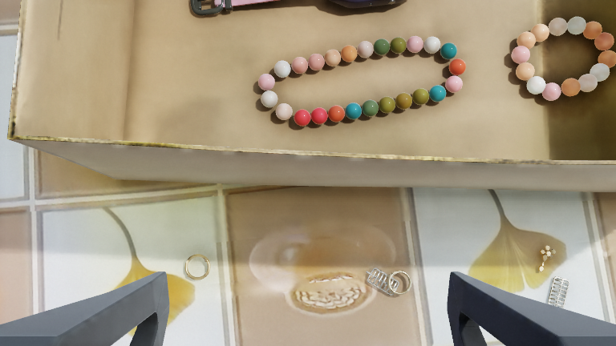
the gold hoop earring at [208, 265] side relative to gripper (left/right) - left
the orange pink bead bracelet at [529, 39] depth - 33.6 cm
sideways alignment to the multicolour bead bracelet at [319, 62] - 0.6 cm right
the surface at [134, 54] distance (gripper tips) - 21.2 cm
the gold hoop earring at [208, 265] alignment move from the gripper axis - 5.4 cm left and 6.2 cm down
